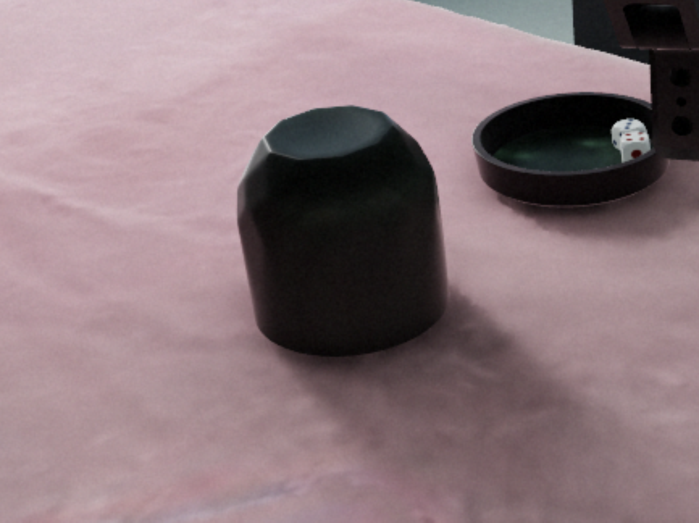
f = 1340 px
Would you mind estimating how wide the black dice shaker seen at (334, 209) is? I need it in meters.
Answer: 0.072m
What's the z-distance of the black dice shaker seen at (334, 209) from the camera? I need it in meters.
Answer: 0.451m
